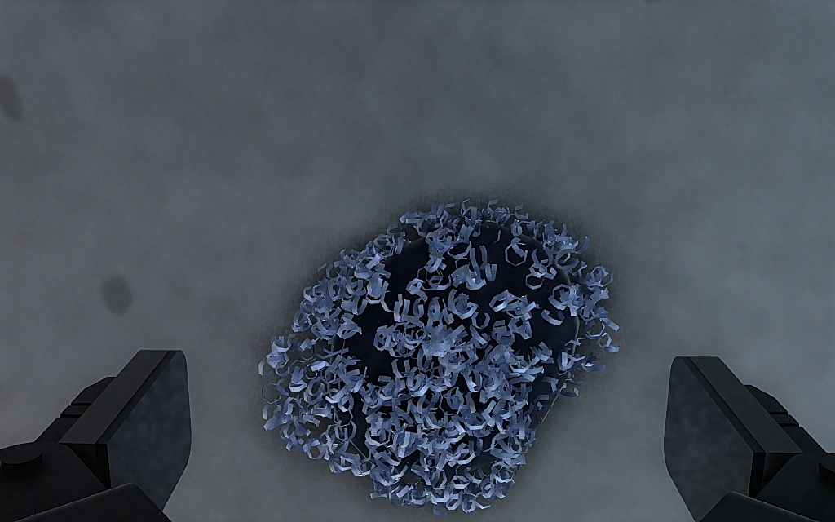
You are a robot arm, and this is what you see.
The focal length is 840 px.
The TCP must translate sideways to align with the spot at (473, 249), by 1 cm right.
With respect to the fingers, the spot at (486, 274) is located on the right.
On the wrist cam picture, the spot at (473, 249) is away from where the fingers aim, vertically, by 2 cm up.
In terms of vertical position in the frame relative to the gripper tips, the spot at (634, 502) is further down.
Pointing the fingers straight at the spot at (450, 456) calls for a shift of 0 cm right and 2 cm down.
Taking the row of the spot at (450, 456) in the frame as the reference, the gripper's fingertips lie above it.
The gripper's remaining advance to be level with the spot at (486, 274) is 2 cm.
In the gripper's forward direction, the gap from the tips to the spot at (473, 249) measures 2 cm.
